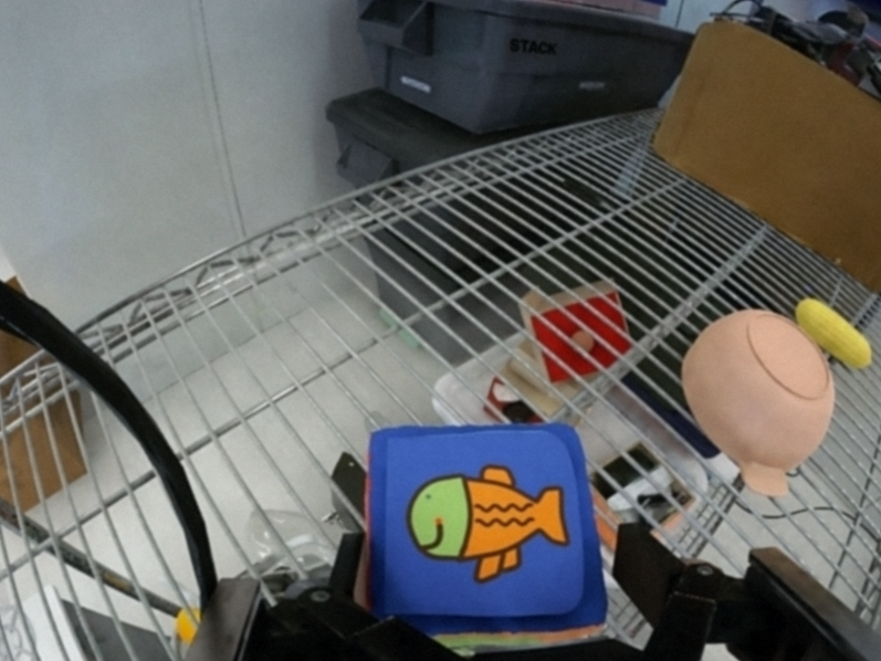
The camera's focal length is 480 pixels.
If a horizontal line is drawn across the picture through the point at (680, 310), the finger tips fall below it.
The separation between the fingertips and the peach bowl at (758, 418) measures 7.6 inches.
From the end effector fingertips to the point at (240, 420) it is 6.6 inches.
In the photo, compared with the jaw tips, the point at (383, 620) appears lower.
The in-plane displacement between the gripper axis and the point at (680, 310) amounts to 7.4 inches right and 3.7 inches up.
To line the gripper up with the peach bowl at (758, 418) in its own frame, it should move 7.0 inches right and 1.1 inches up.
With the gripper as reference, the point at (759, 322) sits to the right.
